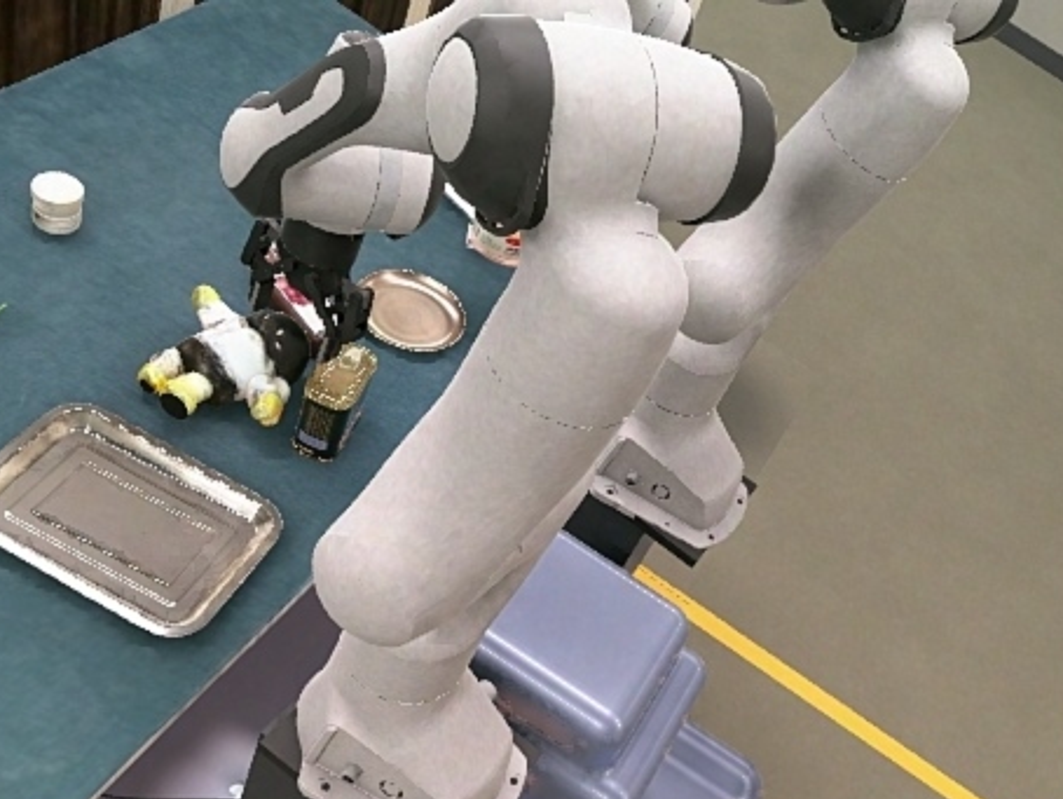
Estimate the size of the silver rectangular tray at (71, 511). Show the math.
Physical size ≈ 26.1 cm
Edges: (2, 447), (241, 585)
Size in pixels = sqrt((241 - 2)^2 + (585 - 447)^2) = 276 px
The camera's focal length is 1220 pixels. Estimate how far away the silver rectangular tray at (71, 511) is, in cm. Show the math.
Distance from the camera = focal length * physical size / size in pixels = 1220 * 26.1 / 276 = 115.4 cm
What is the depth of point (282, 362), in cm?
132.0
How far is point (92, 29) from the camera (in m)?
1.938
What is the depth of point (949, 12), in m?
1.066
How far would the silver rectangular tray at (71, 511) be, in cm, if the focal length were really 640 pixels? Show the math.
Distance from the camera = focal length * physical size / size in pixels = 640 * 26.1 / 276 = 60.5 cm
